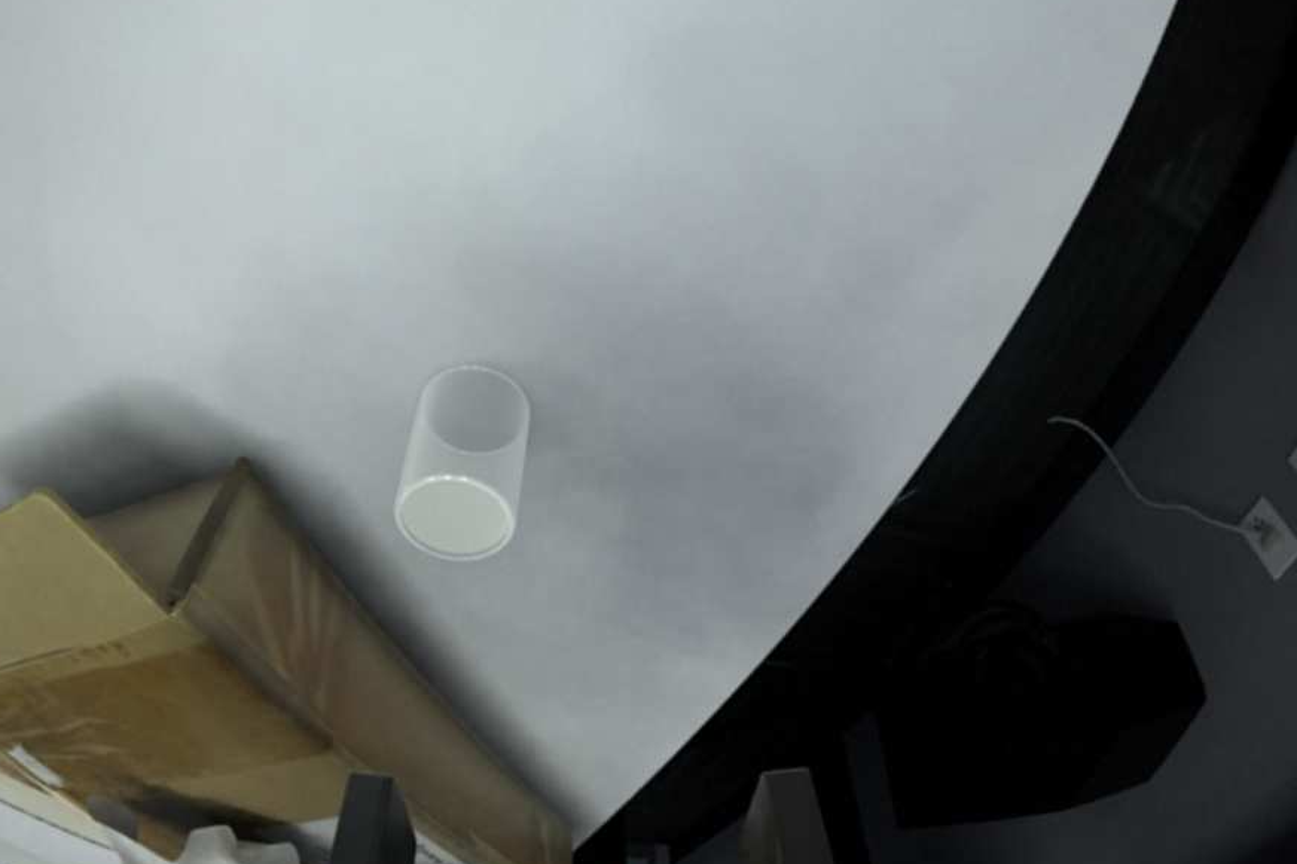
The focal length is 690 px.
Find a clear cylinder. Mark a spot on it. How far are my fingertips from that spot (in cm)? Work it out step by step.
Where the fingertips would meet: pixel (580, 797), depth ≈ 9.8 cm
Clear cylinder: pixel (448, 433), depth ≈ 12.3 cm
Ahead = object depth − fingertip depth = 12.3 − 9.8 = 2.5 cm
Right of the fingertips ≈ -2.4 cm
Down from the fingertips ≈ -5.7 cm
Distance = √(ahead² + right² + down²) = √(2.5² + (-2.4)² + (-5.7)²) = 6.7 cm
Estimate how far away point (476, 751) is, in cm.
23.1
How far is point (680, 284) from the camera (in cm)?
13.0
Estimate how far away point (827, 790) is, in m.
1.258
